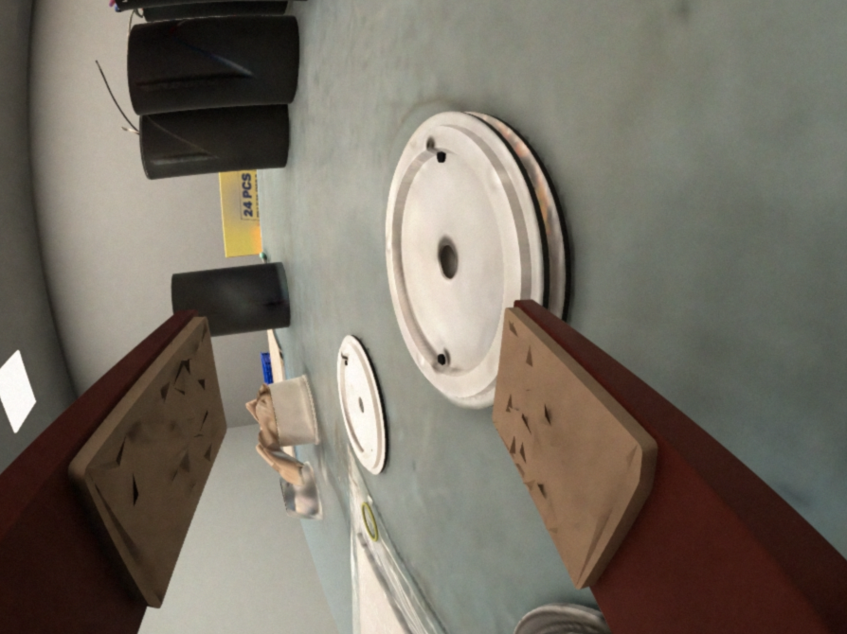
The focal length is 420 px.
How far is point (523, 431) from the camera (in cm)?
5.7
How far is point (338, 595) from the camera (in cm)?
56.3
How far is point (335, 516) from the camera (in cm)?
45.0
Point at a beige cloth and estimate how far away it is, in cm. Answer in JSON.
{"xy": [264, 404], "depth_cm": 45.0}
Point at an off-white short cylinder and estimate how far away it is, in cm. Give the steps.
Position in the image: (302, 413)
Edges: (288, 379), (301, 444)
Span in the image = sqrt((301 - 288)**2 + (444 - 379)**2) = 66 px
True span ~ 7.8 cm
Depth = focal length * true span / span in the image = 420 * 7.8 / 66 = 49.6 cm
